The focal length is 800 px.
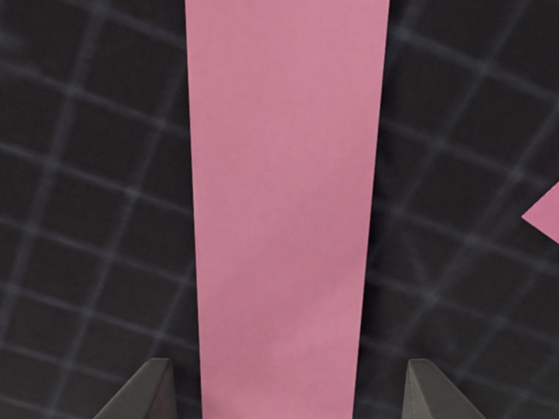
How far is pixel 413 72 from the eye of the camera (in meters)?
0.087

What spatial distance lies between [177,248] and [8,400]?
37 mm

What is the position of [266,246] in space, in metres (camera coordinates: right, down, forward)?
(-0.002, 0.004, 0.096)

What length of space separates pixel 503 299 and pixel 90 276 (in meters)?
0.053

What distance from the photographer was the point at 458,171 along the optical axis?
0.305 ft

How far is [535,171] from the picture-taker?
93 millimetres

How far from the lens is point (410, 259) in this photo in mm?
100

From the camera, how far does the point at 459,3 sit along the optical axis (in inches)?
3.25

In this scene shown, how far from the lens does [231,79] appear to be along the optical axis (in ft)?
0.278

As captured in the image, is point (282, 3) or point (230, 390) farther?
point (230, 390)

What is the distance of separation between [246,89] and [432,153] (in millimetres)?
23

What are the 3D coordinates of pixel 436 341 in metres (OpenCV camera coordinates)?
(0.021, 0.018, 0.107)

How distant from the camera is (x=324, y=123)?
8.8cm

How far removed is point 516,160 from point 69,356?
0.064 m

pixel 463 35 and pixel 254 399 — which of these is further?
pixel 254 399

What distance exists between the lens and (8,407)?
114mm

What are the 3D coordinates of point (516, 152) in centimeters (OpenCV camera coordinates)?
(2.7, -0.7, 9.2)

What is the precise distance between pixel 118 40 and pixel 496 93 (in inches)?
1.63

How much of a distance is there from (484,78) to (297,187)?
2.4 centimetres

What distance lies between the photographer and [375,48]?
0.083 metres
